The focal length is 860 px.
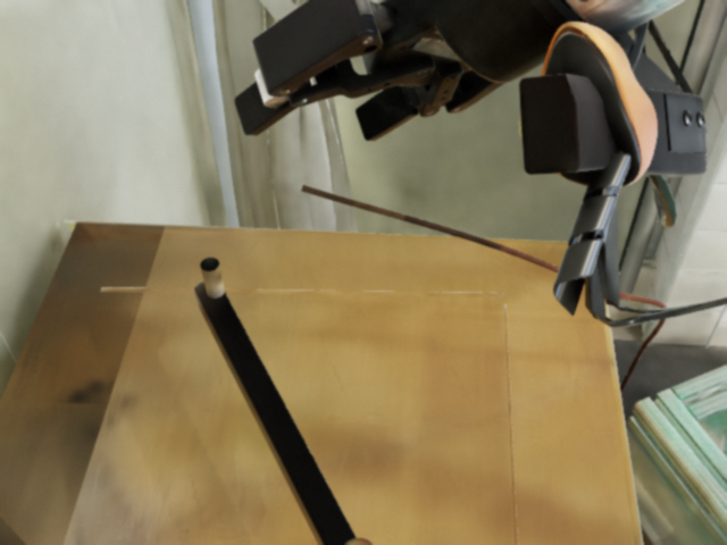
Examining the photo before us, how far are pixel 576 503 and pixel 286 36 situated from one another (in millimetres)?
389

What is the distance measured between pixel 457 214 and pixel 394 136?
0.636 feet

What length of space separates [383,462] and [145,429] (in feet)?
0.584

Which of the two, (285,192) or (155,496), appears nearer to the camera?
(155,496)

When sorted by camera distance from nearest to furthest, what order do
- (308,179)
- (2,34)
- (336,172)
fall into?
(2,34) < (308,179) < (336,172)

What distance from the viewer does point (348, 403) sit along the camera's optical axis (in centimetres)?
65.4

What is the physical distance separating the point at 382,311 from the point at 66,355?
255 millimetres

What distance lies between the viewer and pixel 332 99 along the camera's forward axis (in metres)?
1.227

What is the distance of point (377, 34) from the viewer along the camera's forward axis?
0.358 m

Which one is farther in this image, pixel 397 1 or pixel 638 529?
pixel 638 529

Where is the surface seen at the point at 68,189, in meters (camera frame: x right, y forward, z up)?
(-0.282, 0.825, 0.080)

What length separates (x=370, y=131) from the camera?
498 mm

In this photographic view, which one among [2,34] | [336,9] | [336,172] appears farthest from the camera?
[336,172]

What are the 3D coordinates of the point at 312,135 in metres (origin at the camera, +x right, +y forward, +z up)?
(-0.069, 1.182, 0.188)

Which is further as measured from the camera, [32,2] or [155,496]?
[32,2]

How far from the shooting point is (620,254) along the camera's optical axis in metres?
1.524

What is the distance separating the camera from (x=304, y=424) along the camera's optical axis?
2.106 ft

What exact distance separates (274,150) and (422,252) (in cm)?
53.8

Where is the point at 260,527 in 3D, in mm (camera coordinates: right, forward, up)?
(-70, 588, -174)

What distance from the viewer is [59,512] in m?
0.597

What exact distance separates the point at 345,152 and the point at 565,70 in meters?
1.204

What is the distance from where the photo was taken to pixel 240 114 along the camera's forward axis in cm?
43.2

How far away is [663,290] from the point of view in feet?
5.308
